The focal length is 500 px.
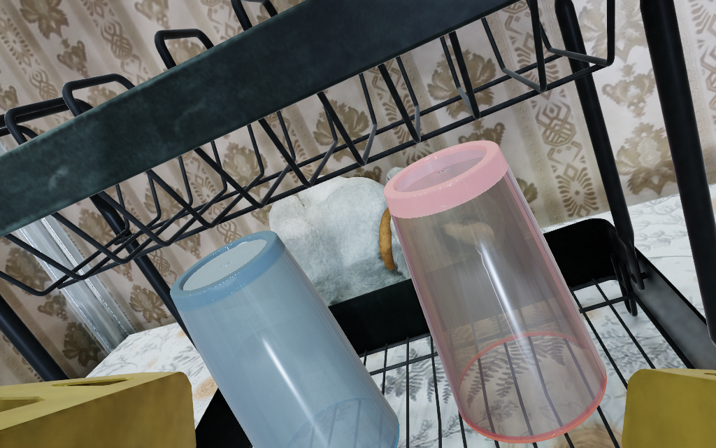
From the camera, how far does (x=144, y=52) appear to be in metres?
0.58

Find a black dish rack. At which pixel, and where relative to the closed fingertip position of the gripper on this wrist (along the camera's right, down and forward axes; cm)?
[363,35], offset (-0.8, -6.5, 3.5)

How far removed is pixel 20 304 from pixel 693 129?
2.671ft

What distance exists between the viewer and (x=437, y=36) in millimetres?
102

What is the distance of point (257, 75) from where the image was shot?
108mm

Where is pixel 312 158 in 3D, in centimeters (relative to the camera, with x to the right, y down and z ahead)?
(-2.3, -3.3, 24.7)

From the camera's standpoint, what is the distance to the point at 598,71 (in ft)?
1.51

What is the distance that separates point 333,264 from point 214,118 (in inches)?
14.58

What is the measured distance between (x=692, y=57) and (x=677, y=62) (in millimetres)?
364

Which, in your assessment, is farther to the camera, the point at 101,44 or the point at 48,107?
the point at 101,44

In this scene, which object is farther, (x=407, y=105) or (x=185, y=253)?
(x=185, y=253)

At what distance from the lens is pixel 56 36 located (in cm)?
60.3

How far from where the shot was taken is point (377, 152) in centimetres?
55.7

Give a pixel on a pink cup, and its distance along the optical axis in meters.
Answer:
(484,235), 0.221 meters

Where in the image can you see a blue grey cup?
(274, 394)

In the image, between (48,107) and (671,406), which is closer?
(671,406)

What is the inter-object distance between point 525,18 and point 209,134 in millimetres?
426

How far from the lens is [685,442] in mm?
56

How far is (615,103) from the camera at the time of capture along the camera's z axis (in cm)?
46.7

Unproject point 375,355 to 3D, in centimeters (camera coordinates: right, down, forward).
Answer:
(1.5, 11.3, 42.7)
